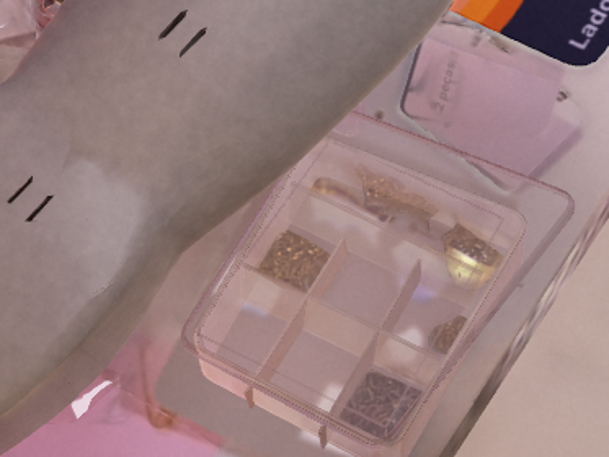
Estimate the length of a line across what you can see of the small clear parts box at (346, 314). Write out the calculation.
Actual size: about 15.8 cm
Endpoints: (279, 416), (457, 148)
Size in the image = sqrt((457 - 279)^2 + (416 - 148)^2) = 322 px
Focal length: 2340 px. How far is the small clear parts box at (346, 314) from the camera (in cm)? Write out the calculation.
Depth = focal length * actual size / size in the image = 2340 * 15.8 / 322 = 114.8 cm
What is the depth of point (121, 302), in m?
0.789
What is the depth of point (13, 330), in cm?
77.0
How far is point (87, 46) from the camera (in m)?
0.790
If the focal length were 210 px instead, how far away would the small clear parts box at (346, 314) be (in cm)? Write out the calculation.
Depth = focal length * actual size / size in the image = 210 * 15.8 / 322 = 10.3 cm
